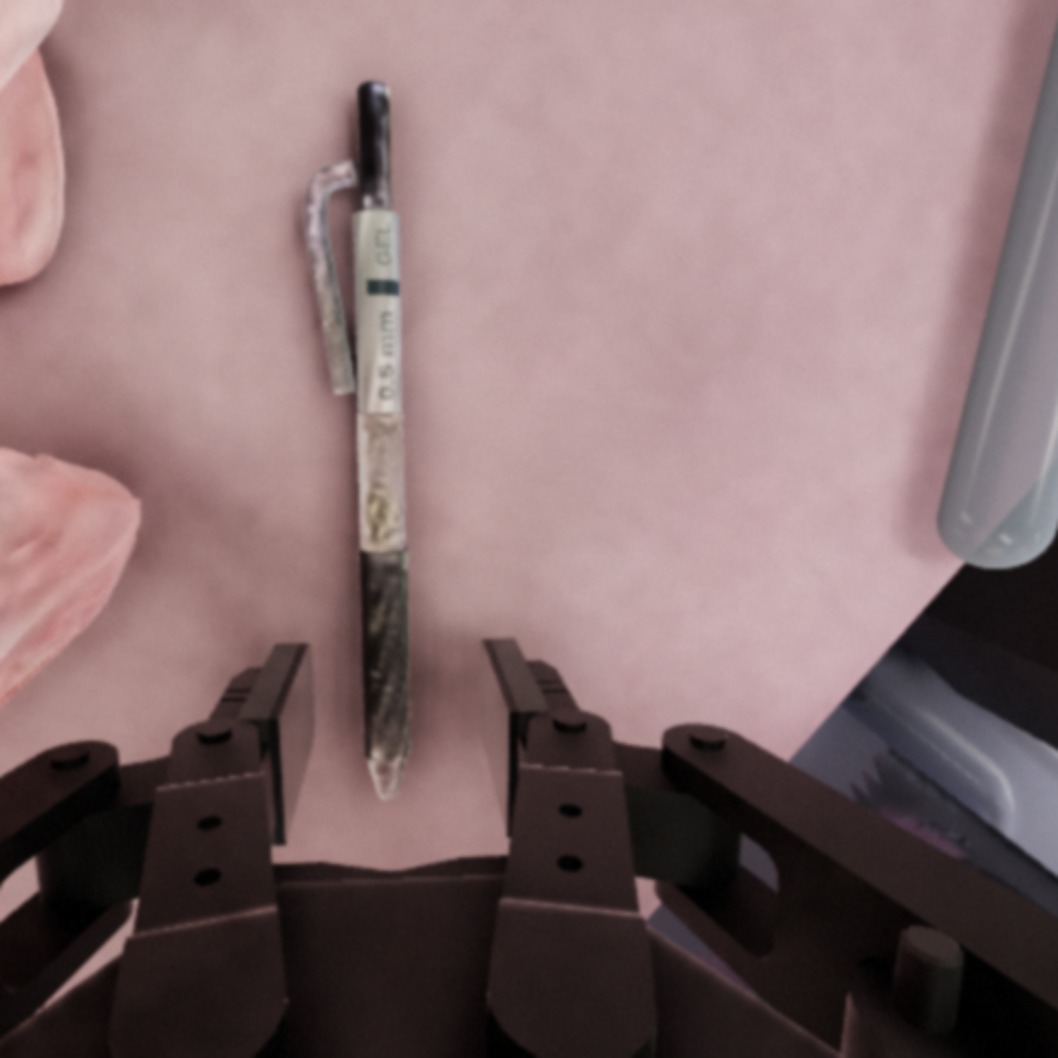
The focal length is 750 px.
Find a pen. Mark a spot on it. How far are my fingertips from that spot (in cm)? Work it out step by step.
Where the fingertips would meet: at (396, 697), depth ≈ 14.9 cm
Pen: at (373, 126), depth ≈ 13.7 cm
Ahead = object depth − fingertip depth = 13.7 − 14.9 = -1.2 cm
Right of the fingertips ≈ -0.4 cm
Down from the fingertips ≈ -10.7 cm
Total distance = √(ahead² + right² + down²) = √((-1.2)² + (-0.4)² + (-10.7)²) = 10.8 cm
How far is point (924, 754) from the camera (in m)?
0.563
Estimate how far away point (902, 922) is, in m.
0.073
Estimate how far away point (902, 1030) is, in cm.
6.8
